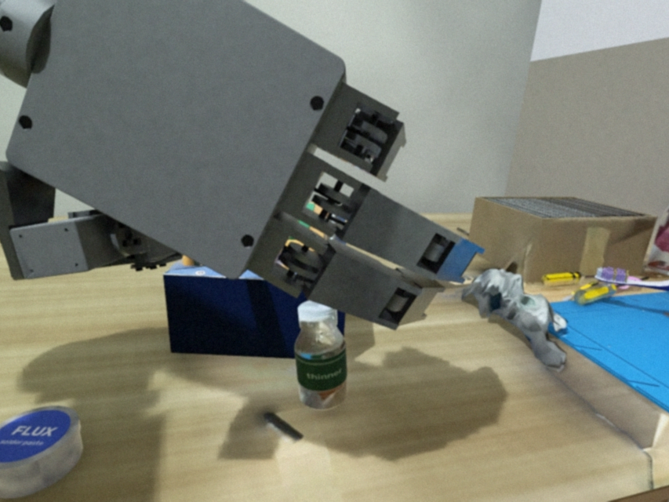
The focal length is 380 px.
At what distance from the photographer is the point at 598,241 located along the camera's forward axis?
0.60 m

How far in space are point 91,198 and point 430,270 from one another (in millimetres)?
150

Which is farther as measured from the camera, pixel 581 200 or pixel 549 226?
pixel 581 200

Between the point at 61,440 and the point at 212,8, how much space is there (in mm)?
264

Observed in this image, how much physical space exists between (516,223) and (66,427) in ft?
2.00

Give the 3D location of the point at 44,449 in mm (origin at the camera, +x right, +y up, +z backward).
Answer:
(-176, -121, -236)

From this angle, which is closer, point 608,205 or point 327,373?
point 327,373

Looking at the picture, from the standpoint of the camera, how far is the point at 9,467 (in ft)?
0.73

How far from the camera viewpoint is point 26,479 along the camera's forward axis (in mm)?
230

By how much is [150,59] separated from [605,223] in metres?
0.67

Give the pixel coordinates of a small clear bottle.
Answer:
(318,383)

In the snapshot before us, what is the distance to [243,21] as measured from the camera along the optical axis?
0.446ft

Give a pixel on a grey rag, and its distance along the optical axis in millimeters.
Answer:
[508,294], 499 millimeters

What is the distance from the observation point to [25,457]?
230mm

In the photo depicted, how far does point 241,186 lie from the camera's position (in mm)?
148

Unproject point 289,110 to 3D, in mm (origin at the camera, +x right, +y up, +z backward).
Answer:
(-17, 52, -142)

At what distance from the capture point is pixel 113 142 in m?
0.15

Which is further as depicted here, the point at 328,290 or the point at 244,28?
the point at 328,290

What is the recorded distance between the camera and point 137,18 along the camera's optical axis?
5.41 inches
